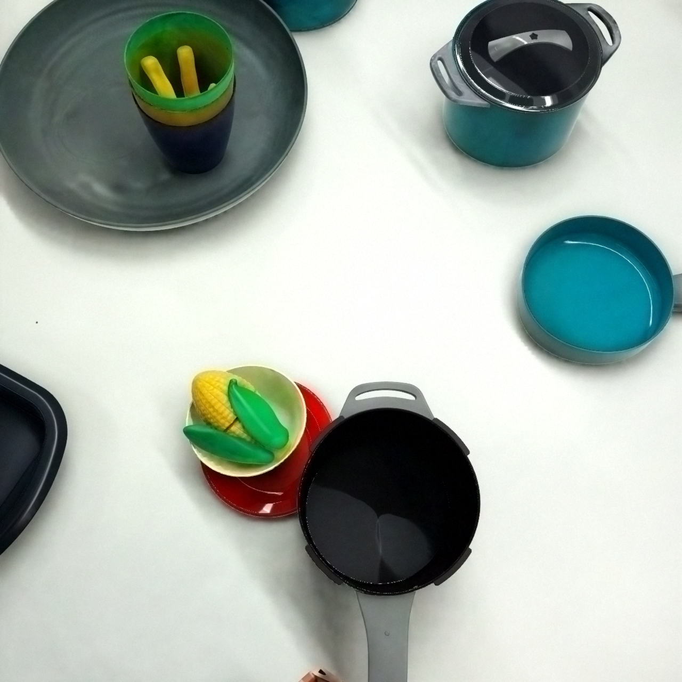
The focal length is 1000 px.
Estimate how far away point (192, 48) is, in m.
0.746
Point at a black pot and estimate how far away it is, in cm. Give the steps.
Position in the image: (362, 532)
Opposite edges: (298, 487), (459, 567)
Size in the image = sqrt((459 - 298)^2 + (567 - 487)^2) = 180 px
True size ≈ 11.6 cm
Depth = focal length * true size / size in the image = 1000 * 11.6 / 180 = 64.4 cm
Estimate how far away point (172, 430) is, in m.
0.719
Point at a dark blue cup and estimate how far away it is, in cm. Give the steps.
Position in the image: (196, 155)
Opposite edges: (150, 135), (232, 120)
Size in the image = sqrt((232 - 150)^2 + (135 - 120)^2) = 83 px
True size ≈ 6.2 cm
Depth = focal length * true size / size in the image = 1000 * 6.2 / 83 = 74.7 cm
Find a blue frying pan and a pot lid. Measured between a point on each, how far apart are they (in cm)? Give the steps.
Blue frying pan: at (627, 278), depth ≈ 77.2 cm
Pot lid: at (540, 64), depth ≈ 74.1 cm
Gap in the image plane ≈ 17.3 cm
Depth gap = 77.2 - 74.1 = 3.1 cm
Distance = sqrt(gap in the image plane^2 + depth gap^2) = sqrt(17.3^2 + 3.1^2) = 17.6 cm
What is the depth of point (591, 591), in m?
0.680
